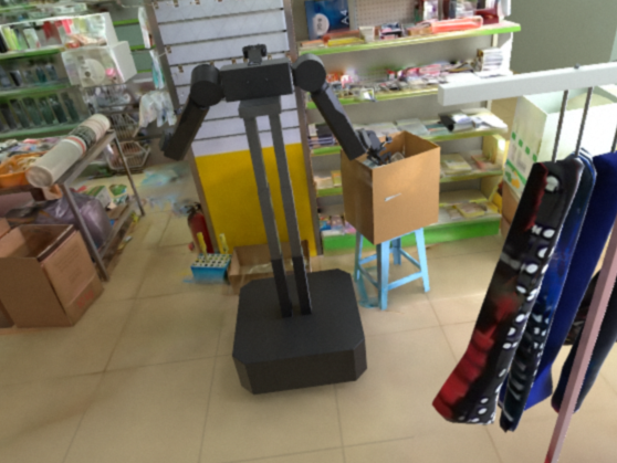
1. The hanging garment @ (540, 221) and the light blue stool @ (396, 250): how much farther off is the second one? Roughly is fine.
Roughly 1.9 metres
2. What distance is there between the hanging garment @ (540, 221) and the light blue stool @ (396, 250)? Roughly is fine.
Roughly 1.9 metres
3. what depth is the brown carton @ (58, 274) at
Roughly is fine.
Roughly 2.6 metres
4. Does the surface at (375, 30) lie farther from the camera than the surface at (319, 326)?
Yep
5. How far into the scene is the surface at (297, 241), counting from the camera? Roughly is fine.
Roughly 1.9 metres
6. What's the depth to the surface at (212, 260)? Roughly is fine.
Roughly 2.9 metres
